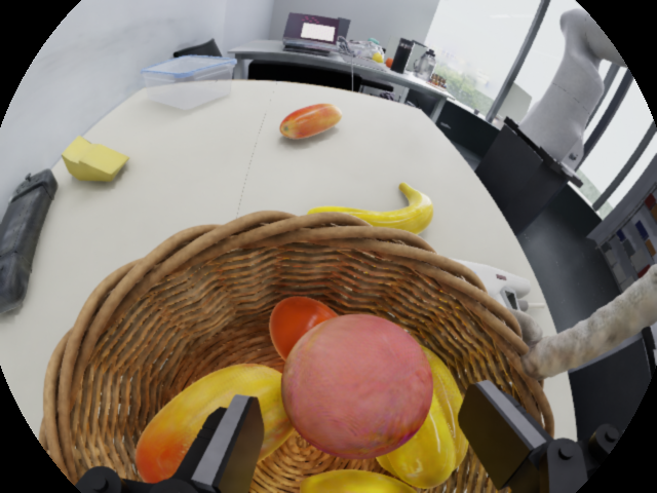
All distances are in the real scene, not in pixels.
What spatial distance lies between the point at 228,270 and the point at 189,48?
92.3 centimetres

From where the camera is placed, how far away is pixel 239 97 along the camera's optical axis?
15.53 inches

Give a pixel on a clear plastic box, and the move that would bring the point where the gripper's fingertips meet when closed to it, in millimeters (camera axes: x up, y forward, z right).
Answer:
(183, 88), offset (326, 228, -261)

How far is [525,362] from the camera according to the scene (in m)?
0.070

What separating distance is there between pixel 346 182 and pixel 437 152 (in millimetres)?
248

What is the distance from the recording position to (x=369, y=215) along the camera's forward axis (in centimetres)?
20.4

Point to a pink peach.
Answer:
(349,367)

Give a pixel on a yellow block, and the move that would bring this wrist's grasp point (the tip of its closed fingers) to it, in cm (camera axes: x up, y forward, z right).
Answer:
(91, 156), offset (16.8, 11.0, -30.4)

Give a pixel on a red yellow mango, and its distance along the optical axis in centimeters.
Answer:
[314, 119], 29.4 centimeters

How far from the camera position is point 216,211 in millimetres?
215

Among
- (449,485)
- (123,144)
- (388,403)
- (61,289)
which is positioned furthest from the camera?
(123,144)

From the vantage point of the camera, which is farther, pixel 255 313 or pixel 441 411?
pixel 255 313

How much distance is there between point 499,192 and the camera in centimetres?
43.3

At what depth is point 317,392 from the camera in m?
0.064

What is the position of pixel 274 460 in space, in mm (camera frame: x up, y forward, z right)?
(-126, 100, -32)

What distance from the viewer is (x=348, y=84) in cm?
151.9

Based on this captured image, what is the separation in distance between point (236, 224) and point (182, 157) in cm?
25.2

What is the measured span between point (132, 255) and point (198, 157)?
0.498 feet

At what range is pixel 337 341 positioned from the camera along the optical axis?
7.4 cm

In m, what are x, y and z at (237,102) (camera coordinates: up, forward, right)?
(0.273, 0.377, -0.172)

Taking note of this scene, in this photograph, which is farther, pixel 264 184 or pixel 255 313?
pixel 264 184
